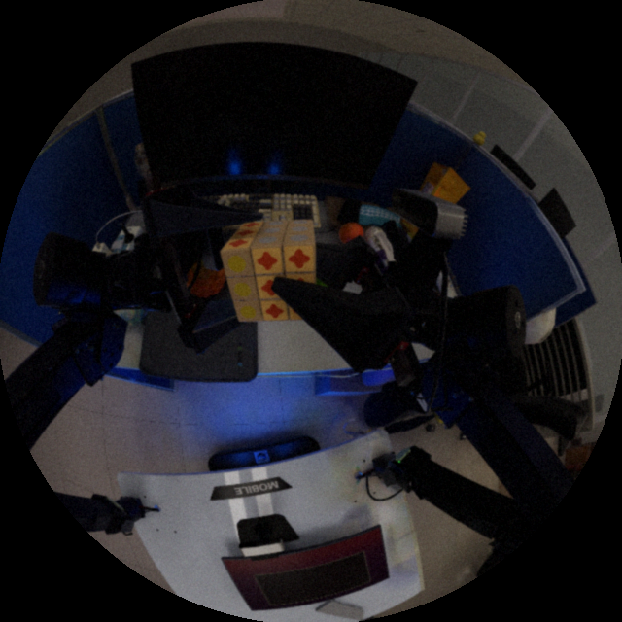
Question: closer one? the puzzle cube at [263, 244] / the black monitor at [277, 105]
Reply in plain English.
Answer: That would be the puzzle cube.

Question: depth of the spot at [350, 423] relative to the spot at [216, 514], how much more
Reply in plain English.
Answer: 32.8 inches farther.

Question: Is the spot at [168, 123] more remote from the camera than the spot at [277, 201]? (Y/N)
Answer: N

